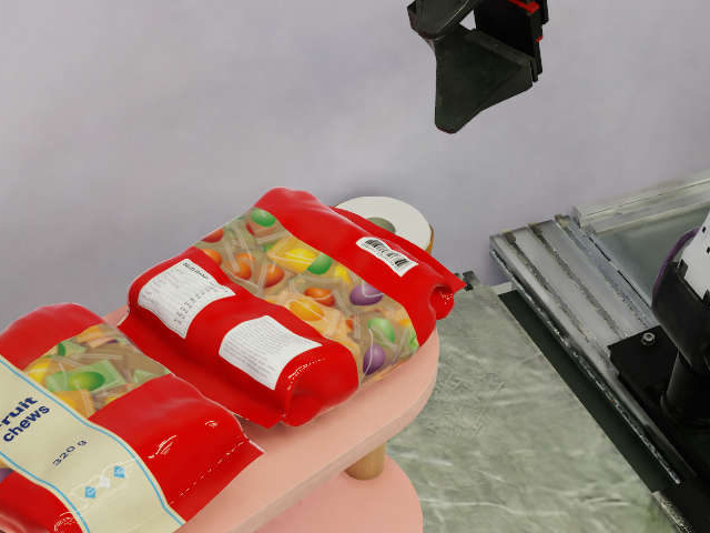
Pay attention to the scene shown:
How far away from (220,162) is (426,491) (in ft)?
1.10

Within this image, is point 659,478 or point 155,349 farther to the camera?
point 659,478

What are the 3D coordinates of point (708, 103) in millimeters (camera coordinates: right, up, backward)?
(349, 160, -1787)

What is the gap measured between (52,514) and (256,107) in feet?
2.25

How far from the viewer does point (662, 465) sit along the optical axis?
156.9cm

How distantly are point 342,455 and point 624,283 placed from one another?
737mm

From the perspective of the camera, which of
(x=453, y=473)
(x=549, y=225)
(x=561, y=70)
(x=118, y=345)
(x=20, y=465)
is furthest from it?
(x=549, y=225)

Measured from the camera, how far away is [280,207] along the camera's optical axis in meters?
1.11

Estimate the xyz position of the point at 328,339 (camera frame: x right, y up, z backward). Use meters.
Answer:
(-0.015, -0.041, -1.035)

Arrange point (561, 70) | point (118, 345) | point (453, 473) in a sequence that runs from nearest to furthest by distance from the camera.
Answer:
point (118, 345)
point (453, 473)
point (561, 70)

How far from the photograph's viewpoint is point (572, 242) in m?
1.77

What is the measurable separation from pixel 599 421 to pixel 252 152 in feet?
1.30

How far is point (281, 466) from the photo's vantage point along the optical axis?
103.0 cm

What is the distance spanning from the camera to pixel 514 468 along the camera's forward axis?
60.47 inches

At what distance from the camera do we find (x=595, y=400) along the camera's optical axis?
1.66 meters

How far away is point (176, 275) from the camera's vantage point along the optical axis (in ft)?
3.45

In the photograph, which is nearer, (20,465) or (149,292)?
(20,465)

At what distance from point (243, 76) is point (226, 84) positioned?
1.6 centimetres

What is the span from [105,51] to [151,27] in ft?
0.14

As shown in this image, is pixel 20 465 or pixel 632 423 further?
pixel 632 423

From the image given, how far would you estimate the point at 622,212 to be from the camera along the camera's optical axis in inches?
70.87

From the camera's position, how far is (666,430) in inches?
61.89

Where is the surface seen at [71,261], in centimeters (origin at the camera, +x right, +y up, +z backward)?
(-24.4, 0.4, -156.5)
